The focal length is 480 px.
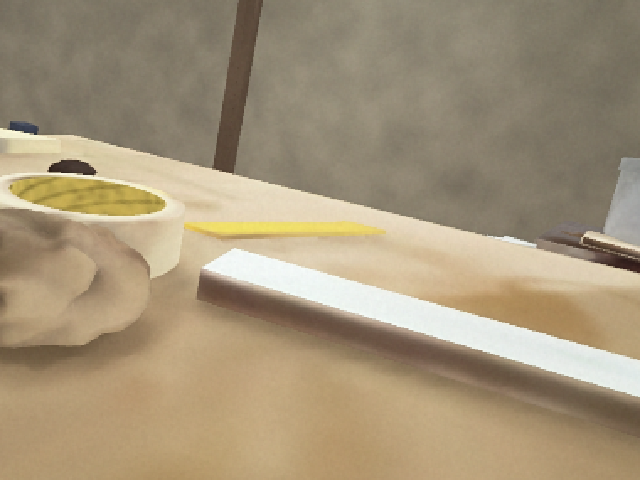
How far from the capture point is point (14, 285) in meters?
0.140

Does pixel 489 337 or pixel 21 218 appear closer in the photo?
pixel 21 218

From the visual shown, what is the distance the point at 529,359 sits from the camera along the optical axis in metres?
0.202

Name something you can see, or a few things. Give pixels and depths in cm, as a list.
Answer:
- cream block (5, 145): 42.8 cm
- white strip (494, 364): 19.9 cm
- yellow strip (246, 233): 33.4 cm

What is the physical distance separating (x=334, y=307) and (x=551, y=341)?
101 millimetres

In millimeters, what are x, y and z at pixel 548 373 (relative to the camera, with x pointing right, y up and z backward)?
(87, -52, -196)

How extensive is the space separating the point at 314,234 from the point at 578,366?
0.695 ft

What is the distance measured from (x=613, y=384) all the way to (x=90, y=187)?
0.276 m

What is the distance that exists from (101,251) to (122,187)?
0.116 meters

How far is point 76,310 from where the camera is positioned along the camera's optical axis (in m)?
0.151

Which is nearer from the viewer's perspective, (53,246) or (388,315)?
(53,246)

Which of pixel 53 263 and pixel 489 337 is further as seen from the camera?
pixel 489 337

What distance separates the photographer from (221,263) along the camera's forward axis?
0.227 m

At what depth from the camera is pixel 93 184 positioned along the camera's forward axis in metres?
0.274

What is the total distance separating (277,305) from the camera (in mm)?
211

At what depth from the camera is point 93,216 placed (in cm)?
20.5

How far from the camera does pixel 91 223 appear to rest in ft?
0.651

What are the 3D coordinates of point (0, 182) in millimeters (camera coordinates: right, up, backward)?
(-161, 29, -223)
